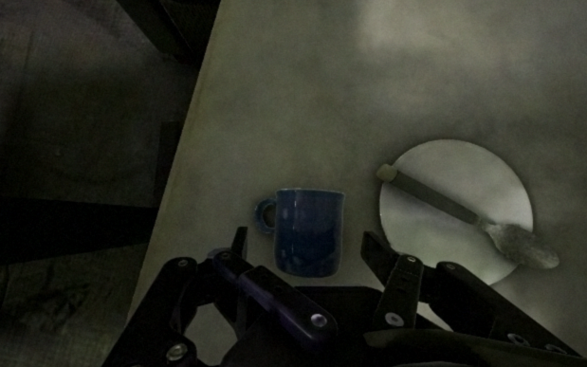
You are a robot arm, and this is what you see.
Prompt: What depth does the camera see the blue mug at pixel (300, 246) at? Give it in mm. Tell me briefly.
Response: Depth: 157 millimeters.

Prompt: I want to know how far the spoon at pixel (524, 240) is from the camera. Give it in mm. Tell me briefly.
Response: Estimated at 194 millimeters.

Prompt: dist point (172, 150) to the blue mug at pixel (300, 246)? Give it in mm. Tell me briefly.
Response: I'd say 608 millimeters.

Prompt: Which is nearest the camera out of point (172, 150) and point (546, 335)? Tell me briefly.
Response: Point (546, 335), by the look of it.

Prompt: Point (363, 107) — depth? Give it in mm. Tell me briefly.
Response: Its depth is about 237 millimeters.

